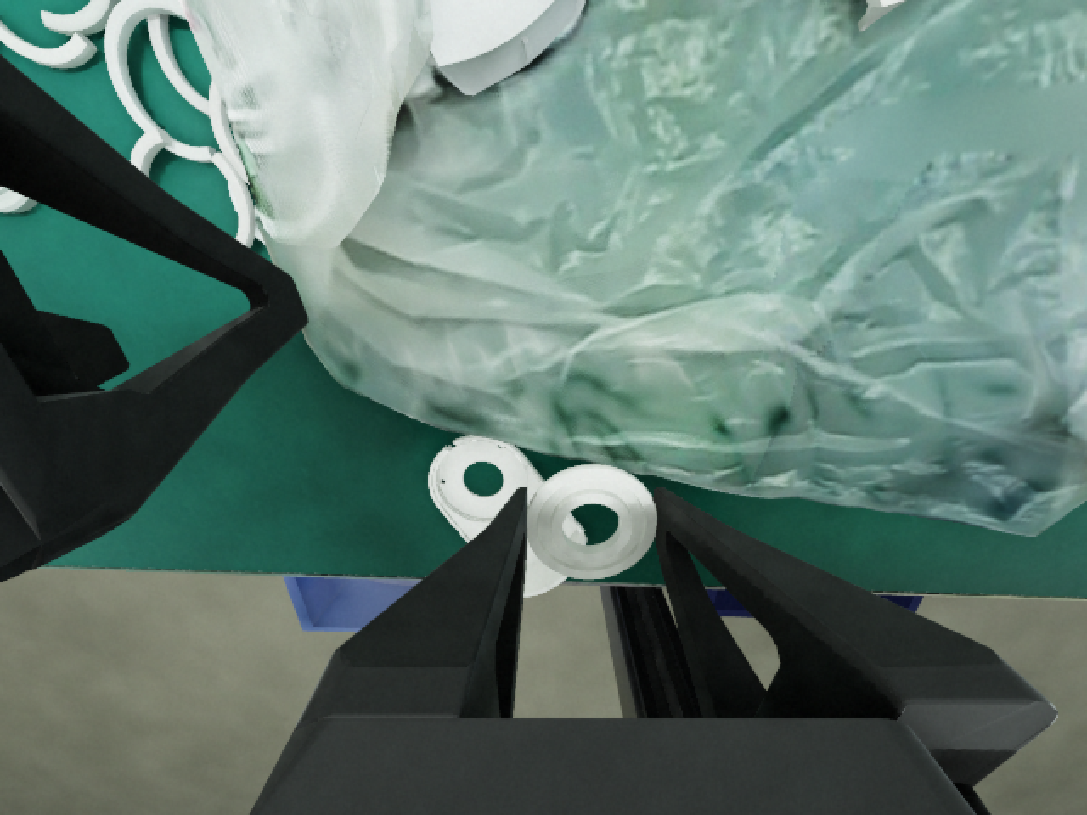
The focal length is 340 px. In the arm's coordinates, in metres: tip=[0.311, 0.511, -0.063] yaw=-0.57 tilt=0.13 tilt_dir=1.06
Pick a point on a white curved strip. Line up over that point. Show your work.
White curved strip: at (162, 24)
Spot straight below the gripper: (579, 454)
Error right in the picture ~ -0.152 m
Error up in the picture ~ 0.160 m
Picture right, in the arm's axes = (cos(yaw), sin(yaw)) = (cos(-0.57), sin(-0.57)) = (0.842, -0.540)
Picture up, in the arm's axes = (-sin(yaw), cos(yaw)) = (0.540, 0.842)
Move = error right * picture right + error up * picture up = -0.152 * (0.842, -0.540) + 0.160 * (0.540, 0.842) = (-0.042, 0.217) m
New position = tip + move = (0.311, 0.511) + (-0.042, 0.217) = (0.269, 0.728) m
Distance to move = sqrt((-0.042)**2 + 0.217**2) = 0.221 m
Already lined up (within 0.02 m)? 0.221 >= 0.02, so no
